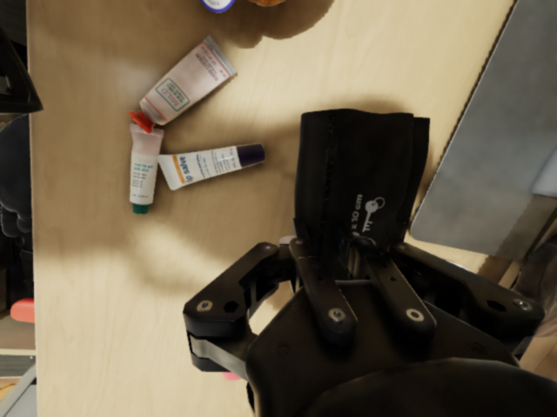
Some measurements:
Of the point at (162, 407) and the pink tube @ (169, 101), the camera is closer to the pink tube @ (169, 101).
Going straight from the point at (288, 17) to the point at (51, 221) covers 24.7 cm.
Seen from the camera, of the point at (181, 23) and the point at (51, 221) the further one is the point at (51, 221).
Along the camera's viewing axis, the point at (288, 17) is 16.2 cm out.
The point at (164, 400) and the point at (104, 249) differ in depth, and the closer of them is the point at (104, 249).
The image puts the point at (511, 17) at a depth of 18.9 cm.
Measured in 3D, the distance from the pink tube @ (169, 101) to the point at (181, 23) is 5.5 cm.
